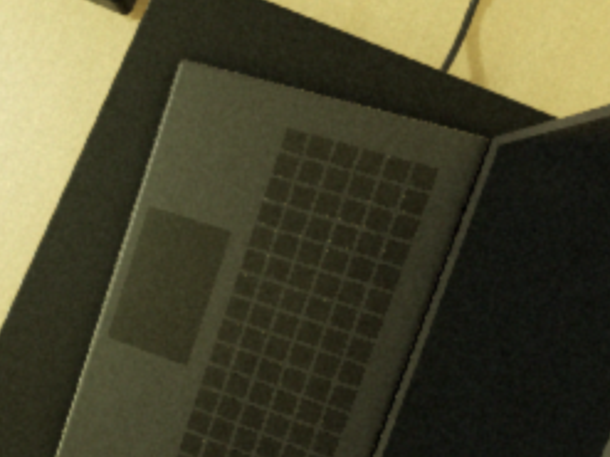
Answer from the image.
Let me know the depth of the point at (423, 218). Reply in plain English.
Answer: About 521 mm.
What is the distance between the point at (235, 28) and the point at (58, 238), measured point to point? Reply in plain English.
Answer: The distance is about 217 mm.
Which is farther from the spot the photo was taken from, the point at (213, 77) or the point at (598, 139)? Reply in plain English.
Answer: That's the point at (213, 77).
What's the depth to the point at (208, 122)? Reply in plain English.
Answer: It's about 521 mm away.
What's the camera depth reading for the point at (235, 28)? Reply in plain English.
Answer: 541 mm or so.
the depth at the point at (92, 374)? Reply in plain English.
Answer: Around 508 mm.
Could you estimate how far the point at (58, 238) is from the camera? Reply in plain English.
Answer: It's 528 mm away.
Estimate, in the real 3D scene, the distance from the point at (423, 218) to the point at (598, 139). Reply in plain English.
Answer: 147 mm
